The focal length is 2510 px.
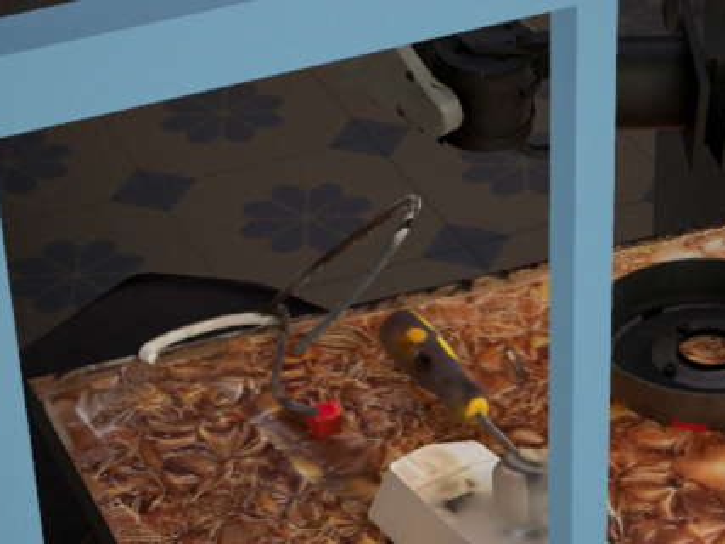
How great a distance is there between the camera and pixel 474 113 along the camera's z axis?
147.4 cm

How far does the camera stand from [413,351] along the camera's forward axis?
1550mm

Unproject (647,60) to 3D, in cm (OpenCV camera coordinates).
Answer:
(16.7, -12.4, 147.2)

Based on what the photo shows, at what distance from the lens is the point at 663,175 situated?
7.774 ft

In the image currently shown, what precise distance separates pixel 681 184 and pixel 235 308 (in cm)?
43.4

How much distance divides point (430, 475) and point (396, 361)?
0.139 metres

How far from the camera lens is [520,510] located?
1397 mm

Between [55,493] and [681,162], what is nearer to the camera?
[55,493]

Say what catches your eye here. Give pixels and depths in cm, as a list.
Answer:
- screwdriver [469,405]: 151.2 cm

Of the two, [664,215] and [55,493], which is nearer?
[55,493]

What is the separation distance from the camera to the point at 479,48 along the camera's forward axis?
1.462 metres

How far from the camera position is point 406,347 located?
155.4 cm

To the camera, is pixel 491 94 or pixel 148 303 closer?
pixel 491 94

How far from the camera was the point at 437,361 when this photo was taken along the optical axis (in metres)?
1.539

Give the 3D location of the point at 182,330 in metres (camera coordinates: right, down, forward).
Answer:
(-0.116, 0.038, 1.617)

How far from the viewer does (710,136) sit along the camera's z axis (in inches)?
58.84

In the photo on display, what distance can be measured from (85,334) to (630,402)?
2.583ft

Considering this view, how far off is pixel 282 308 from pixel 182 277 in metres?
0.617
